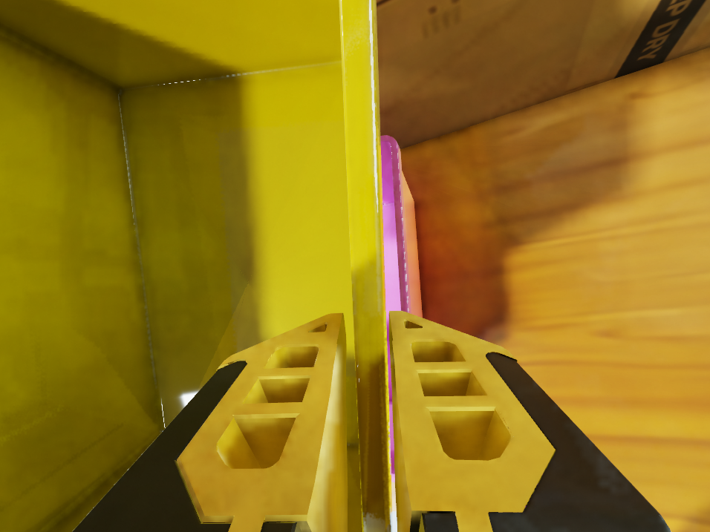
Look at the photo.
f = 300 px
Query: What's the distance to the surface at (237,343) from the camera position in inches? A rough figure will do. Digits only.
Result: 9
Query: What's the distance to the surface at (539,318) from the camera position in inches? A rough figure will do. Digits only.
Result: 14
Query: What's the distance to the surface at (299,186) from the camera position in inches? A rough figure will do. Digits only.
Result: 8
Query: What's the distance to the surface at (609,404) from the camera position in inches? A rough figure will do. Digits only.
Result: 12
